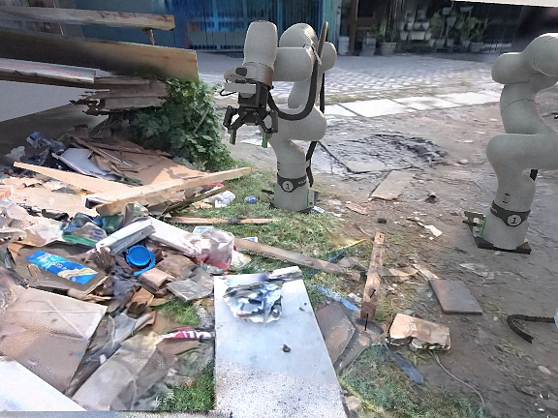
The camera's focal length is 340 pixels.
Camera distance of the big wooden board near (71,47), in centimeters? No need to be exact. Tell me briefly. About 130 centimetres.
which of the long wooden plank near (53,15) and the tan sheet near (57,325) does the camera see from farther away
Tell me briefly. The long wooden plank is deeper.
How much distance separates the camera from the spot at pixel (511,222), in centimeters? No need to be exact. Tell me briefly. Somewhere near 111 centimetres.
is the camera less than 60 centimetres away from the long white block near (117,235)
True or false? false
Could you estimate how far the pale chunk near (434,333) is from the camera, in centimeters? No need to be exact. Tell me briefly. Somewhere near 81 centimetres.
